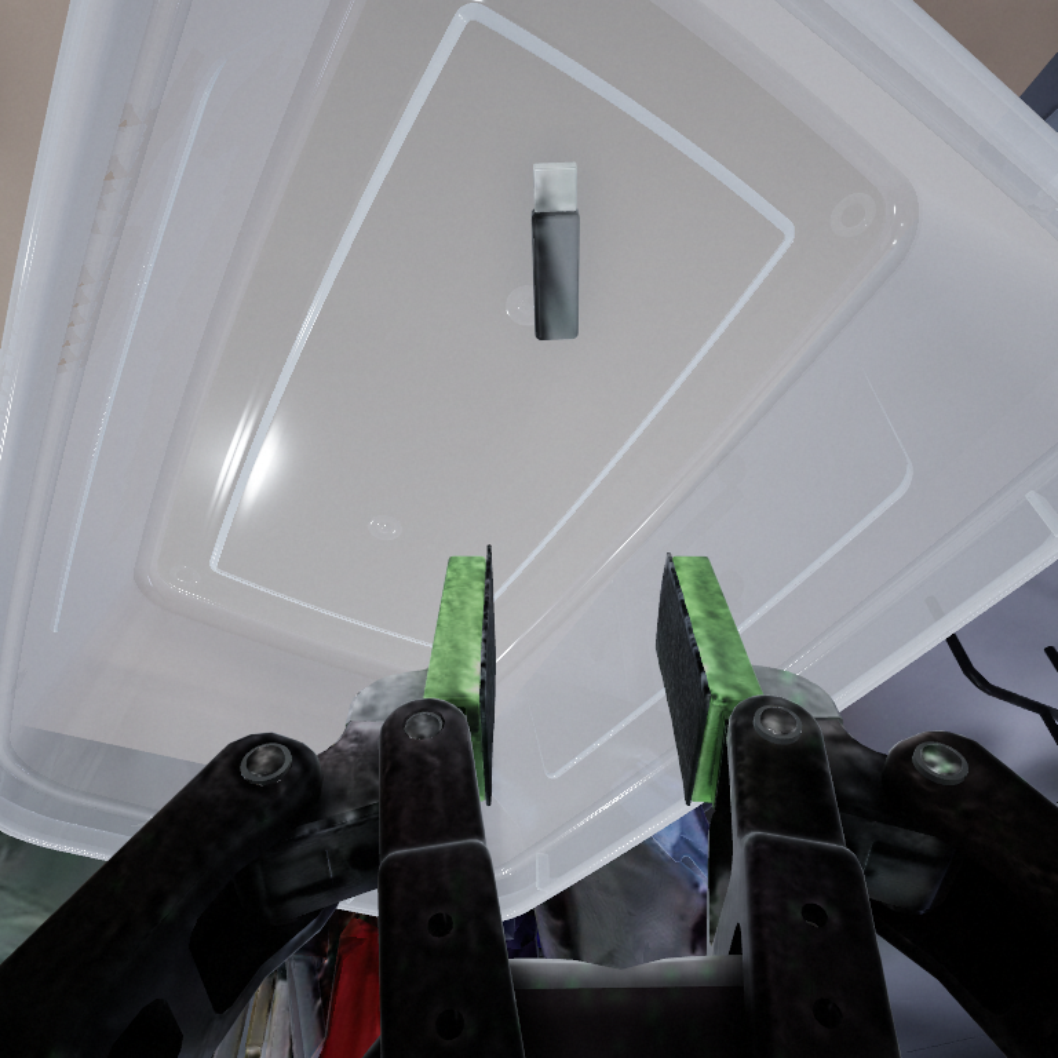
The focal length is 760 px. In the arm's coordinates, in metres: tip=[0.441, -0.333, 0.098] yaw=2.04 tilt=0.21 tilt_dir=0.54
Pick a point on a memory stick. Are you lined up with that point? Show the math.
Memory stick: at (561, 281)
Where the gripper would land: (553, 303)
Error right in the image ≈ 0.002 m
Error up in the image ≈ 0.007 m
Image right, in the arm's axes = (cos(yaw), sin(yaw)) = (cos(2.04), sin(2.04)) = (-0.452, 0.892)
Image up, in the arm's axes = (-sin(yaw), cos(yaw)) = (-0.892, -0.452)
Move = error right × image right + error up × image up = 0.002 × (-0.452, 0.892) + 0.007 × (-0.892, -0.452) = (-0.007, -0.001) m
Goal = tip + move = (0.441, -0.333) + (-0.007, -0.001) = (0.434, -0.334) m
Distance to move = √((-0.007)² + (-0.001)²) = 0.007 m
Lined up (within 0.02 m)? 0.007 < 0.02, so yes
